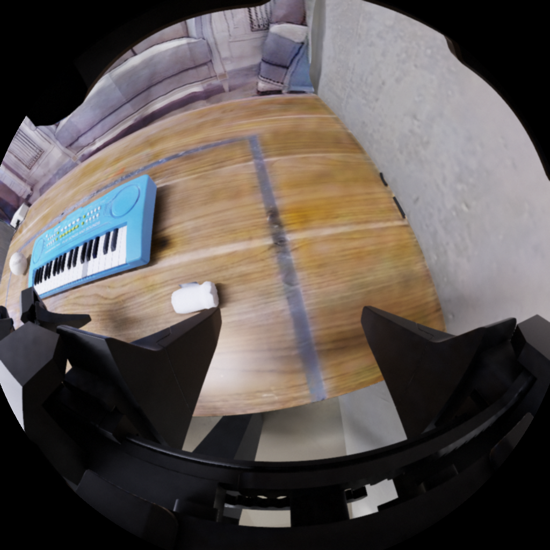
Next: point (225,358) or point (207,268), which is closer to the camera?

Point (225,358).

How much farther into the scene does point (212,449) lie than the blue keyboard seen at (80,243)?

0.178 m.

Could you tell me how far apart the blue keyboard seen at (80,243) and point (204,214) really are?

0.251 m.

Tell me the distance from the viewpoint to the small white cylinder seen at (198,296).

0.226 m.

From this vantage point, how far off is point (219,275)?

0.265 m.

